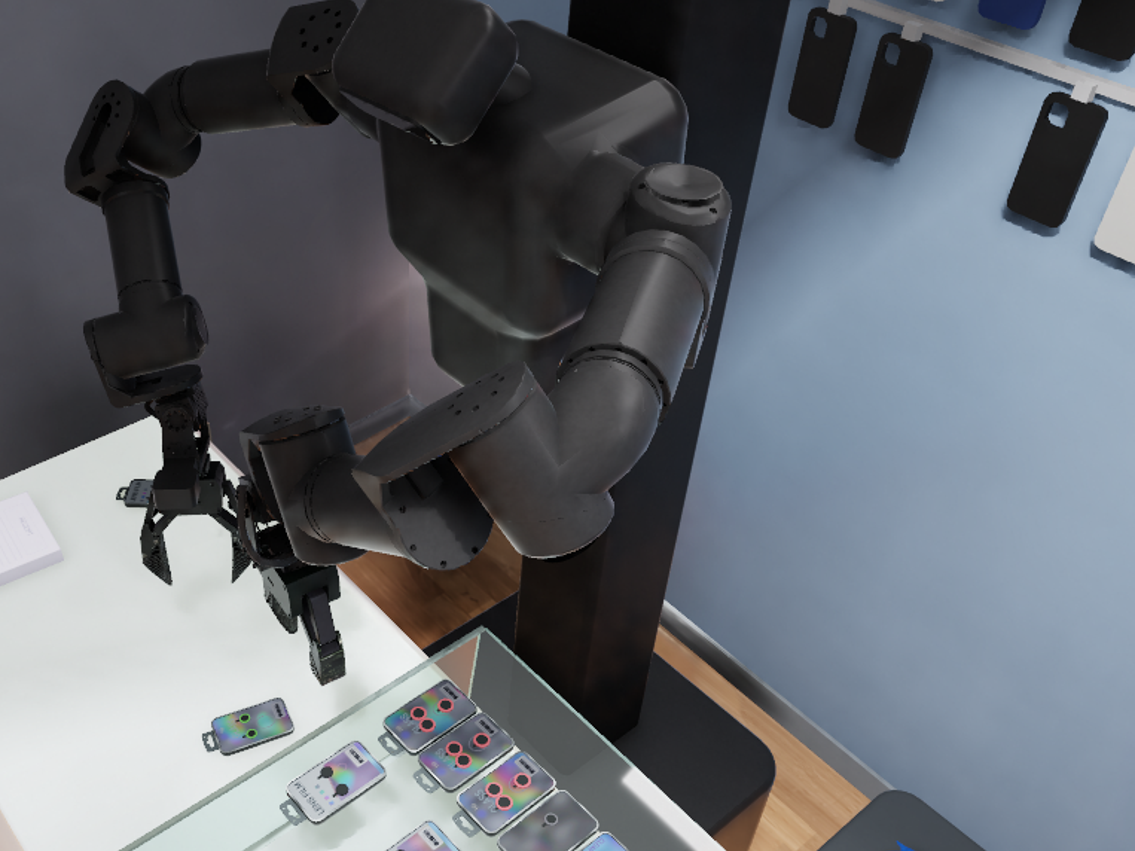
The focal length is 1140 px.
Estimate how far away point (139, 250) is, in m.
1.321
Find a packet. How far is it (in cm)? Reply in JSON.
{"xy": [421, 725], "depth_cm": 118.9}
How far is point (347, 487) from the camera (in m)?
0.872
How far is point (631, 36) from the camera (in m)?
1.110
